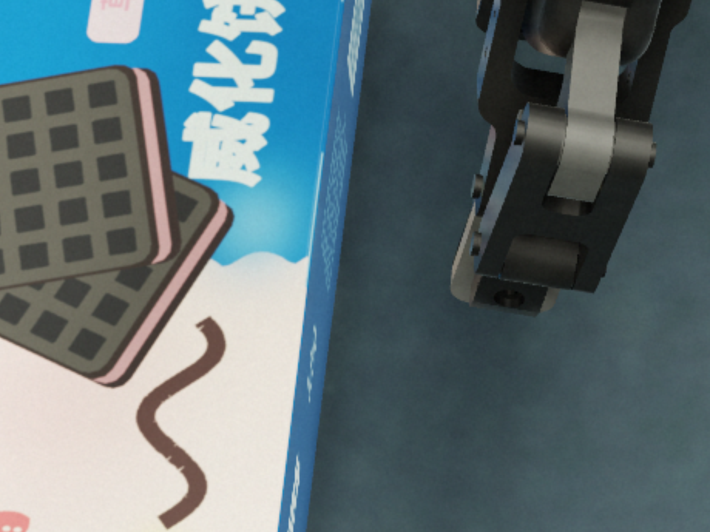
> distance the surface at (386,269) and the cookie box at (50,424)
around 0.11 m
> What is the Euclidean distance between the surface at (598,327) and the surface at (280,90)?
around 0.09 m
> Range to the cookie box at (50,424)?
around 1.20 m
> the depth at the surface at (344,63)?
around 1.26 m
